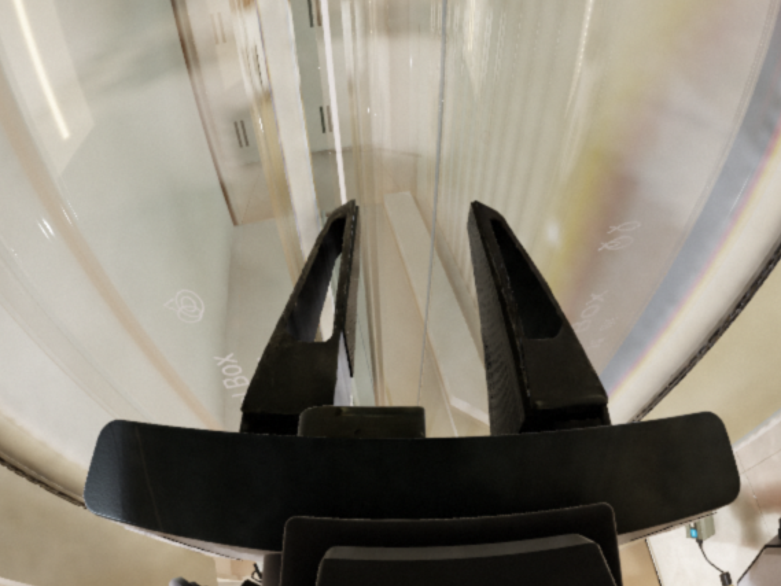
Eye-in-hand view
1. Would lining up on the spot at column 294, row 2 mean heading right?
No.
2. What's the forward offset of the spot at column 294, row 2 from the fingertips along the tool axis? Answer in centimeters.
41.4 centimetres.
